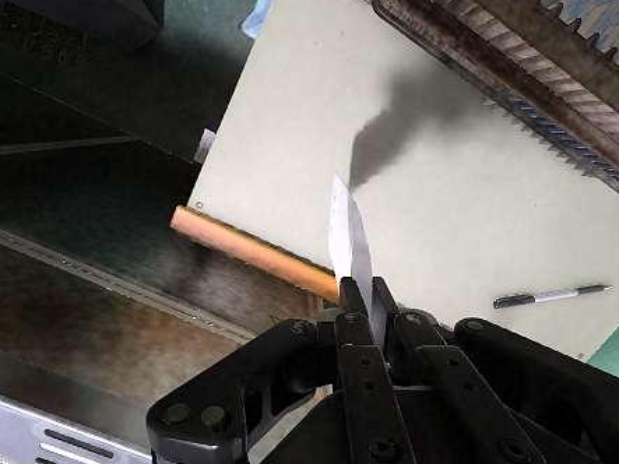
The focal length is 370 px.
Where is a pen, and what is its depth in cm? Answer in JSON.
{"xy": [516, 302], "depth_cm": 50.3}
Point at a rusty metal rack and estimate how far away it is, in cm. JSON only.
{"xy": [491, 6], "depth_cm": 20.8}
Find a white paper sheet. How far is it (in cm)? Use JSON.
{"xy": [350, 228], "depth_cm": 21.3}
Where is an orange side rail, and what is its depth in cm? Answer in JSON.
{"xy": [271, 263], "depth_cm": 48.7}
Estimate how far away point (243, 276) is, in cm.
59.8
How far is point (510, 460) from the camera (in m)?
0.07
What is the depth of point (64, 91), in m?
1.20
